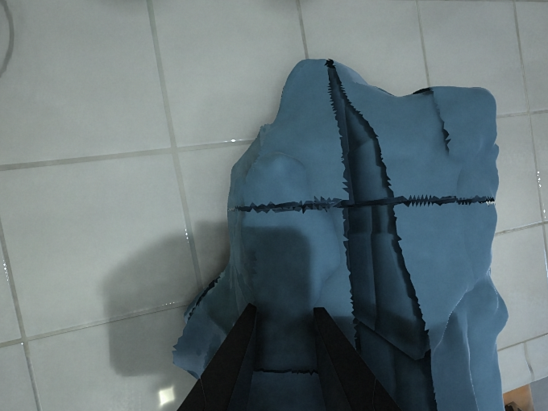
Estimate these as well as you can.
How far into the scene is pixel (130,380), counting from the camera? (Unit: mm)
It's roughly 132 millimetres from the lens.
How far forward until the jaws are level with pixel (225,86)? (Unit: mm)
107 millimetres in the pointing direction.
Estimate how far pixel (225,86) sits to the left or right of the gripper tips. (Unit: mm)
43 millimetres left, more or less.
Pixel (130,380) is the target. How far do I shift sideways and vertically to align? (Unit: mm)
Go 106 millimetres left and 82 millimetres down.
